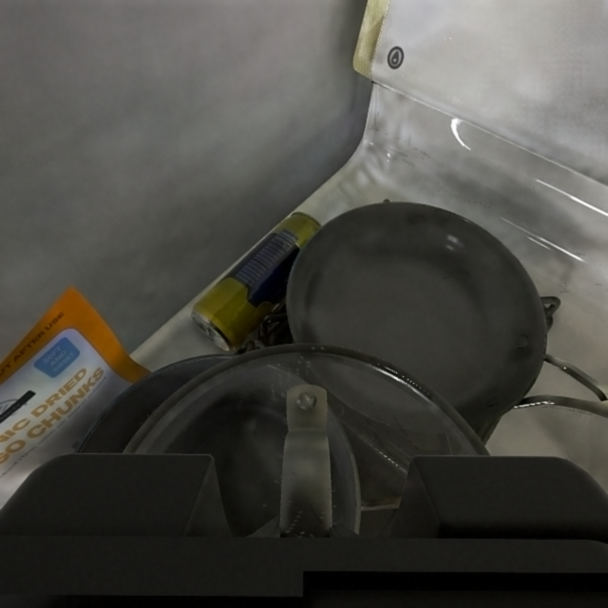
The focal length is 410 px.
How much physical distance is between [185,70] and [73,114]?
0.089 meters

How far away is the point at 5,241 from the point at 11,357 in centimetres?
11.5

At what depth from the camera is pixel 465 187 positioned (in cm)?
46.6

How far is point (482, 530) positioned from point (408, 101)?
482 millimetres

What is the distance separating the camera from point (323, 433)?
0.491 feet

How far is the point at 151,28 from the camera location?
26.1 centimetres

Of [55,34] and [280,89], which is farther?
[280,89]

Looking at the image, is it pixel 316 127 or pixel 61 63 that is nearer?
pixel 61 63

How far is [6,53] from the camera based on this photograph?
0.687ft

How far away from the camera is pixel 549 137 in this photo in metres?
0.336

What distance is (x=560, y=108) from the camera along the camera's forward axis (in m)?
0.322

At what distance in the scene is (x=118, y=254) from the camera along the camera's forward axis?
0.348 m

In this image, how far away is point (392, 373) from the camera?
7.59 inches

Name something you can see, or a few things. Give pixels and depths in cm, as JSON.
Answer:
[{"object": "yellow drink can", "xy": [235, 292], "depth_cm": 36.7}, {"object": "grey frying pan", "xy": [476, 289], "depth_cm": 37.7}]

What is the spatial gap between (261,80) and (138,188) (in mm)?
147

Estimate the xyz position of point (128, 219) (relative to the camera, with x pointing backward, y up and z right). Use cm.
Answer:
(-33.5, 6.9, -14.3)

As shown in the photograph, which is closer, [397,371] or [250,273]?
[397,371]

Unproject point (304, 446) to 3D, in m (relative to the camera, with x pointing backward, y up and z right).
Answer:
(-0.140, -0.049, 0.000)
